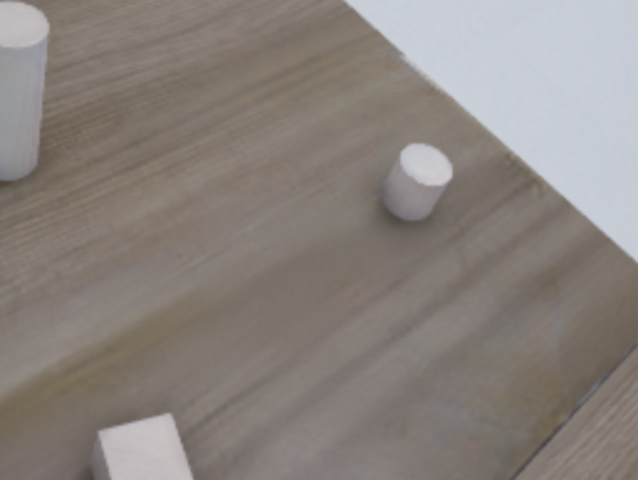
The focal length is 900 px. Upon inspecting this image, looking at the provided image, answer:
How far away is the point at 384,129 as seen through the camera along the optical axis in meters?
0.53

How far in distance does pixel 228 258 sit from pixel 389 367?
93mm

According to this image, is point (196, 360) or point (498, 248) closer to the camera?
point (196, 360)

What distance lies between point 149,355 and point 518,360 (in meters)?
0.18

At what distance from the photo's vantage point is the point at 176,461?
0.35 metres

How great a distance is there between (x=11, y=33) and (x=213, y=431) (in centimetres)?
18.9

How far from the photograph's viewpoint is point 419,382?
43.6 cm

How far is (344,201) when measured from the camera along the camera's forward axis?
490 millimetres

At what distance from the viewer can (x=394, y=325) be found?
1.482 feet

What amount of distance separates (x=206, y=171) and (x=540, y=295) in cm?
18.9

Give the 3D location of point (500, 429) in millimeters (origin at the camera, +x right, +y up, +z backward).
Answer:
(84, -87, -435)

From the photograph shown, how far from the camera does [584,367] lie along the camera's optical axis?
47.1 cm

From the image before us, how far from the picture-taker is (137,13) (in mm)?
532

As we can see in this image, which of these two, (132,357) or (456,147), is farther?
(456,147)

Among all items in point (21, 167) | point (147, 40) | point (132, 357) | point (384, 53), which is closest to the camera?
point (132, 357)

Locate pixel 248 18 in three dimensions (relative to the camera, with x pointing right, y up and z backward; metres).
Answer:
(-0.044, 0.139, -0.558)

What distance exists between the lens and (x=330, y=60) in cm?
55.6
